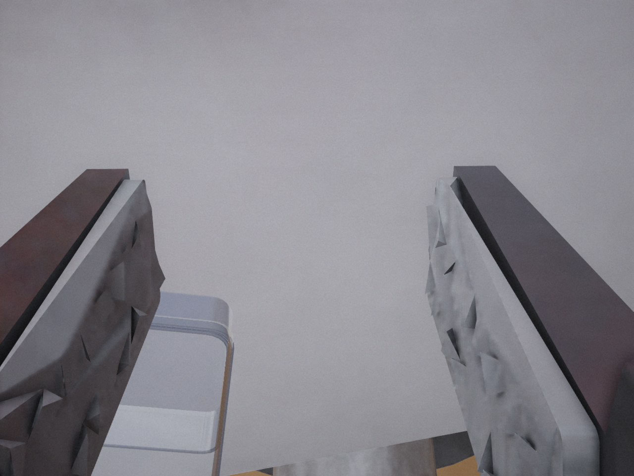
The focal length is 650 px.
Estimate the true distance between the spot at <99, 393> and the spot at <145, 287>. Tell me briefly.

Roughly 15 millimeters.

i need the depth for the spot at <145, 287>
Tell me briefly.

Estimated at 66 millimeters.

Please report the distance between the lens and the spot at <464, 458>. Answer in a sentence.

I'd say 941 millimeters.

Find which of the spot at <424, 454> and the spot at <0, 450> lies farther from the camera. Answer in a sentence.

It would be the spot at <424, 454>.

How far away from the viewer does the spot at <318, 470> sit? Tell me briefly.

Close to 604 millimeters.

How far is the spot at <99, 393> from where the picture was taken? Answer in a sentence.

I'd say 52 millimeters.

What is the depth value of the spot at <514, 309>? Tell me briefly.

Close to 44 millimeters.

